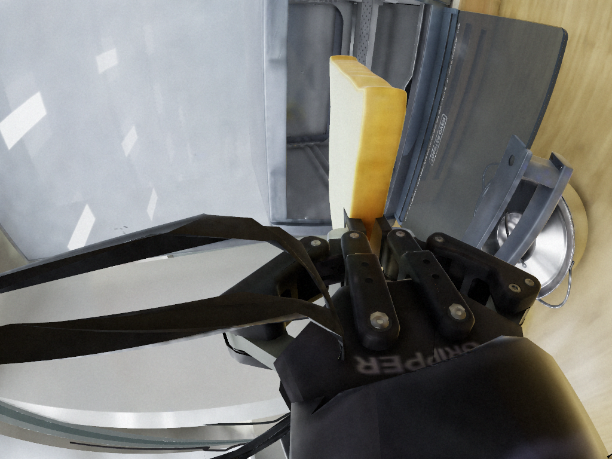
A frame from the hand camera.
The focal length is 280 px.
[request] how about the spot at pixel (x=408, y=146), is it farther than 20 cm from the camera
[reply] Yes
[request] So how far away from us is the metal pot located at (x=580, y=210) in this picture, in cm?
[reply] Somewhere near 15.3 cm.
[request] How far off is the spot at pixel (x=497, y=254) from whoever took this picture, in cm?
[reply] 19.8 cm from the camera.
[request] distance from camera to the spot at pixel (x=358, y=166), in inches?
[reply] Maybe 4.9 in.
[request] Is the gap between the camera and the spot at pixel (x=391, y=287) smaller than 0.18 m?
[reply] Yes
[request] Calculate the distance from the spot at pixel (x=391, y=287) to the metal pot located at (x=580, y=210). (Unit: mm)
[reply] Roughly 215 mm in a straight line.
